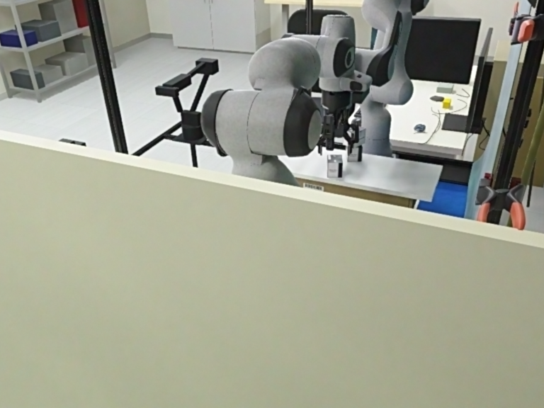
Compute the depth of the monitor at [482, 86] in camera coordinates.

7.5 ft.

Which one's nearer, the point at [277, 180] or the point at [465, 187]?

The point at [277, 180].

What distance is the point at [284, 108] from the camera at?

2.7 ft.

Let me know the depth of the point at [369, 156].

5.7 ft.

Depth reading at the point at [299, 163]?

5.6 ft.

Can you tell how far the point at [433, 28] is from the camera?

9.3 ft.

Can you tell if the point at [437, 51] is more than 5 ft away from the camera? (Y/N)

Y.

